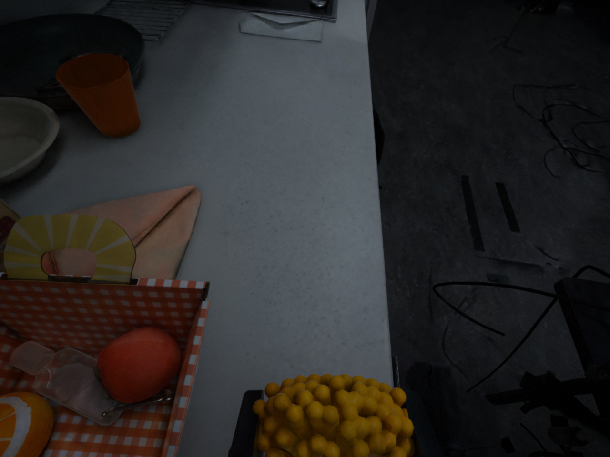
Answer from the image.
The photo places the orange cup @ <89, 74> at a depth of 39.5 centimeters.
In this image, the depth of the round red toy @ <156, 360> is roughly 20.6 centimeters.
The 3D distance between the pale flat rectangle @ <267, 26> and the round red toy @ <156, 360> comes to 67.0 centimeters.
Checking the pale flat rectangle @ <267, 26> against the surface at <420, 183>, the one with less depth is the pale flat rectangle @ <267, 26>.
